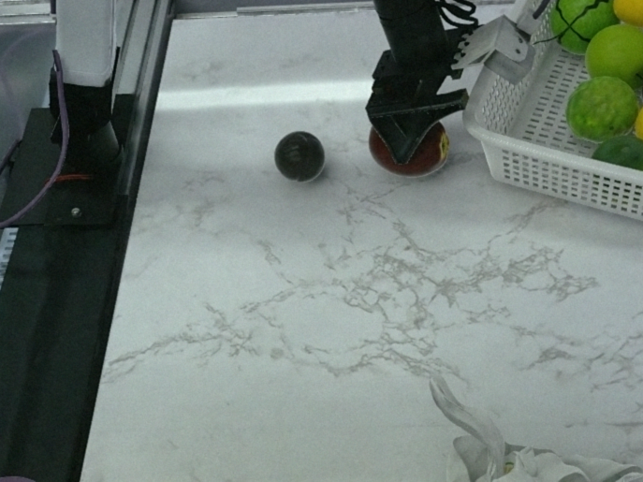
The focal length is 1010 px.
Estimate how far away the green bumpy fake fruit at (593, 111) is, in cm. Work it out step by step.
Real span ≈ 7.8 cm
Edges: (566, 120), (637, 97)
Span in the image = √((637 − 566)² + (120 − 97)²) = 75 px
Depth = focal length × real span ÷ span in the image = 1010 × 7.8 ÷ 75 = 105.0 cm
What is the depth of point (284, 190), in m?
1.110
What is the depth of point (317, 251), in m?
1.051
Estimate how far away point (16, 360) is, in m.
0.985
